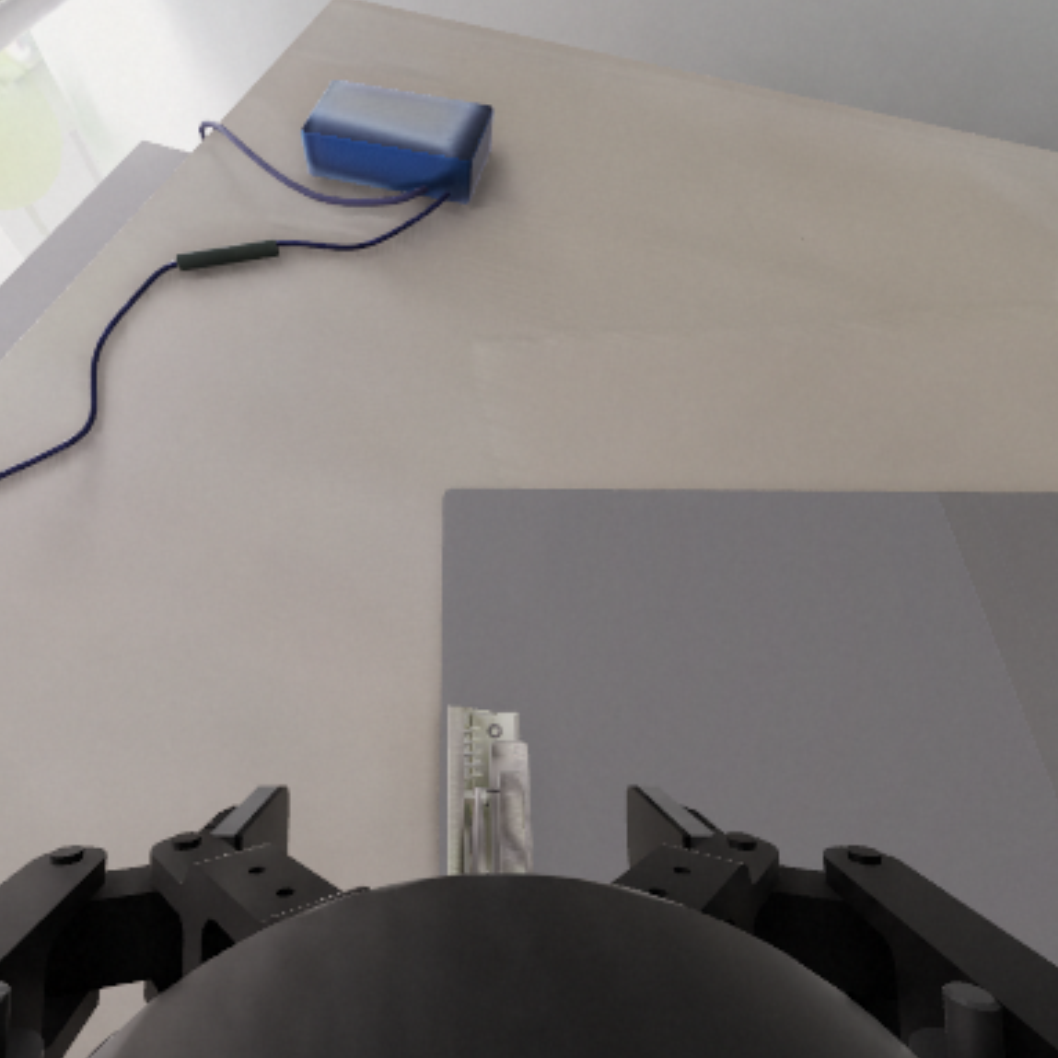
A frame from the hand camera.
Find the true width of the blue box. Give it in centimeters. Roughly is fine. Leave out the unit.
6
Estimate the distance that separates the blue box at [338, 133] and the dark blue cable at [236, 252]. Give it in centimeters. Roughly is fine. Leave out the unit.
10
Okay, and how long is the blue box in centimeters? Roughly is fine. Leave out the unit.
11
